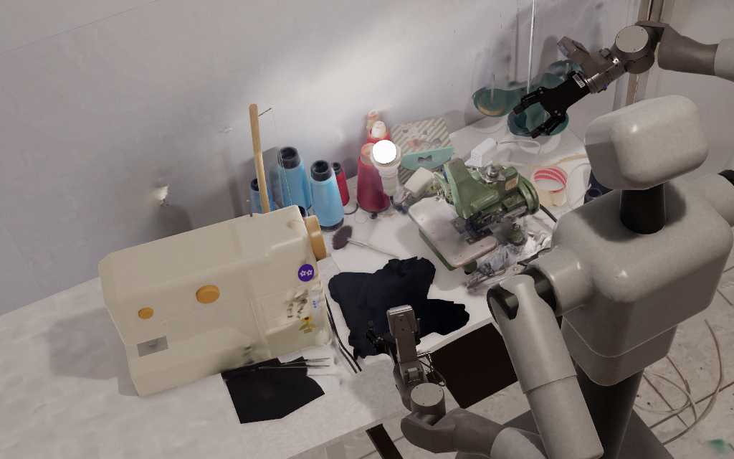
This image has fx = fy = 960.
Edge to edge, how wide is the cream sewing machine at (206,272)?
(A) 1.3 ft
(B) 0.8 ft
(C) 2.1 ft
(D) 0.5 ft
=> A
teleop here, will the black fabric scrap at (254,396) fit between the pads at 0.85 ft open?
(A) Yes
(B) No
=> A
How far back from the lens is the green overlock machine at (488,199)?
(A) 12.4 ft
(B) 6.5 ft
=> B
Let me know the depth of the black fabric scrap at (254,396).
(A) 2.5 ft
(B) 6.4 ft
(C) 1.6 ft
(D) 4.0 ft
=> B
